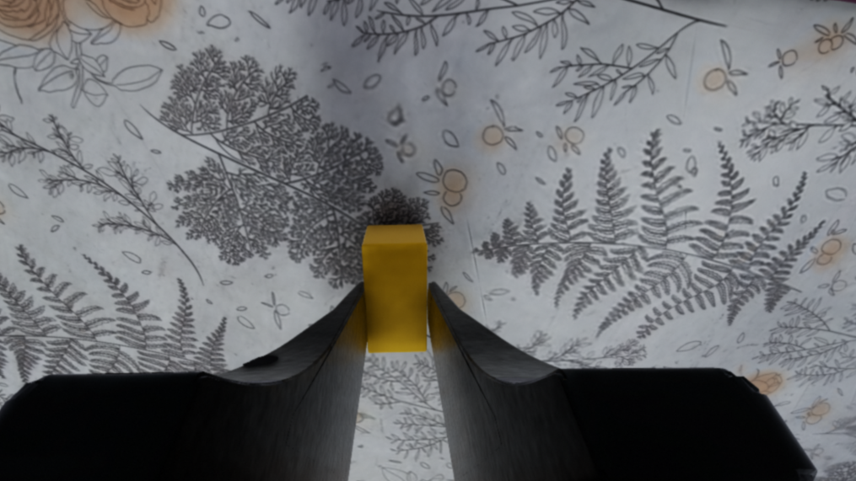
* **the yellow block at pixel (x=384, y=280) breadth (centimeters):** 2.5
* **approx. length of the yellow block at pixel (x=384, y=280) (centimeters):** 5.4
